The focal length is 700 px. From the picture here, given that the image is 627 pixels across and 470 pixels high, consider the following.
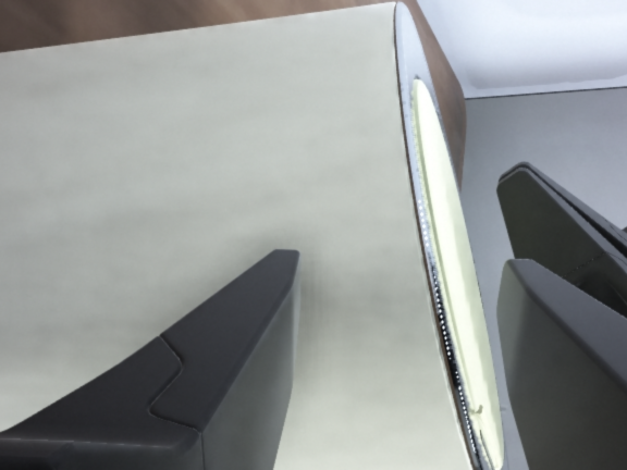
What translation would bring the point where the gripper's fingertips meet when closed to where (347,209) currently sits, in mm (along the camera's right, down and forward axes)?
(-8, -13, 14)

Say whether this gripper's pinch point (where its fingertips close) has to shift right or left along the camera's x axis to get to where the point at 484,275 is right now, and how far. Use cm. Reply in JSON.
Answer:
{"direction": "right", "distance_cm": 21.0}

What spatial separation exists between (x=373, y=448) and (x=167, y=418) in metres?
0.072

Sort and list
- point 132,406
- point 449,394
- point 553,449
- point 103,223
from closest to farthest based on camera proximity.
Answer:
point 132,406 → point 553,449 → point 449,394 → point 103,223

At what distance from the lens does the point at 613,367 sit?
0.071m

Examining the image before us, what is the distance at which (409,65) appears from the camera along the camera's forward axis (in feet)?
0.515

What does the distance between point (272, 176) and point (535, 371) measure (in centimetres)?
6.3

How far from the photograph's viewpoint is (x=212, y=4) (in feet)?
1.389

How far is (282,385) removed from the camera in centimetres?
9.4

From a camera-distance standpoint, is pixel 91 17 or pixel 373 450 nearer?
pixel 373 450

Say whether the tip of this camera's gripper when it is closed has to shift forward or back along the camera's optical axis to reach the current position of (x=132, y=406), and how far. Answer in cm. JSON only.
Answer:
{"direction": "back", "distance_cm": 4.8}

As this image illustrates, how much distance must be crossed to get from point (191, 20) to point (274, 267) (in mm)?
338

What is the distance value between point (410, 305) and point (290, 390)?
0.028m

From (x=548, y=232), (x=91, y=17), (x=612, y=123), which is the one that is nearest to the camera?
(x=548, y=232)

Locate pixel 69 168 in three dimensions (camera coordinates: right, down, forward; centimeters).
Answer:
(-5.2, -1.4, 15.1)

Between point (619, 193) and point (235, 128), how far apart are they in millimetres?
822

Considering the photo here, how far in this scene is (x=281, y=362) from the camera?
0.091 metres

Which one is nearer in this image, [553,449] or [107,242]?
[553,449]

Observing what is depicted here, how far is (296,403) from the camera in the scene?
0.409 feet

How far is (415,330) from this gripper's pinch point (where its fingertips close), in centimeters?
1.1

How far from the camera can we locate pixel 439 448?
0.122m

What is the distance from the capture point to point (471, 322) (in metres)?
0.161

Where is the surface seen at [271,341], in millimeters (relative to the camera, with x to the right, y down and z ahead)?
(-5, 13, 84)

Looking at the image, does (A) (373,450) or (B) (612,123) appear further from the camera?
(B) (612,123)

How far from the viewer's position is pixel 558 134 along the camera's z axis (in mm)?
917

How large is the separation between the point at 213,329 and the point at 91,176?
8.0cm

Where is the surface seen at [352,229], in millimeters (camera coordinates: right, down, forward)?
(7, -1, 123)
